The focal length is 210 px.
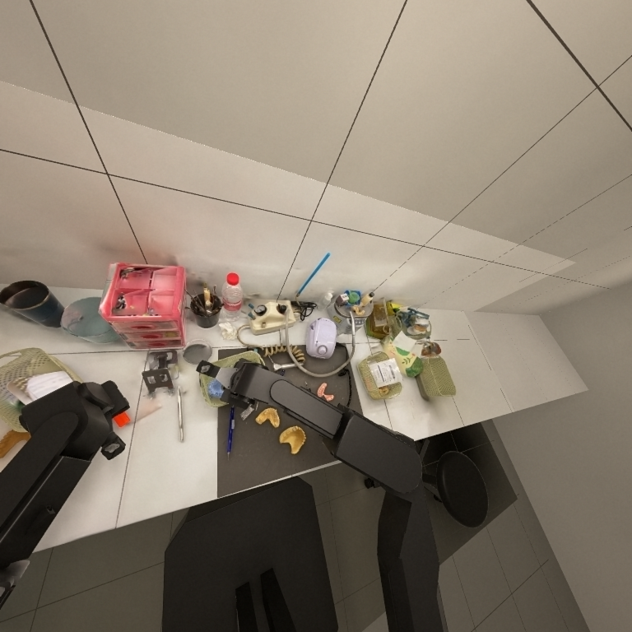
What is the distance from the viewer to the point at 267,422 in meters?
0.650

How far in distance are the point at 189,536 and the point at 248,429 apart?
63.1 cm

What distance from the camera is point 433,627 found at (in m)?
0.341

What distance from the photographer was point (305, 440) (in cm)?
66.8

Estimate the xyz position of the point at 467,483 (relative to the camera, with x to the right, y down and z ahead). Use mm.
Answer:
(797, 884, 1103)

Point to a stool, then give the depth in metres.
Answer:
[459,475], 1.109 metres

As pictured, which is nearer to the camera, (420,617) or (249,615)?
(420,617)

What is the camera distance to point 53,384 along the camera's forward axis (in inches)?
19.77

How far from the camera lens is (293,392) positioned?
1.308 feet

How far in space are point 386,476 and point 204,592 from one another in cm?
99.6

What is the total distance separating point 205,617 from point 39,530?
93.9 centimetres

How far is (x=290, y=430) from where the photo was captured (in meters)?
0.650

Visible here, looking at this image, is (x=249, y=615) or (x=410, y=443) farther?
(x=249, y=615)

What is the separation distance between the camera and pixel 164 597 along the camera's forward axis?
2.406 ft

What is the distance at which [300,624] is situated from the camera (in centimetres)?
82.3

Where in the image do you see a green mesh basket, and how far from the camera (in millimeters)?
(363, 371), 821 millimeters

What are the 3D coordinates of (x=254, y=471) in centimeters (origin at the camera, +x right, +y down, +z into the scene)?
(-17.1, 43.6, 58.4)

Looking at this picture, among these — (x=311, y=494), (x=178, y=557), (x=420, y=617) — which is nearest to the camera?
(x=420, y=617)

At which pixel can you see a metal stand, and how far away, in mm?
(159,372), 560 mm

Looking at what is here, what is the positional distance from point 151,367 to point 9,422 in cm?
24.0
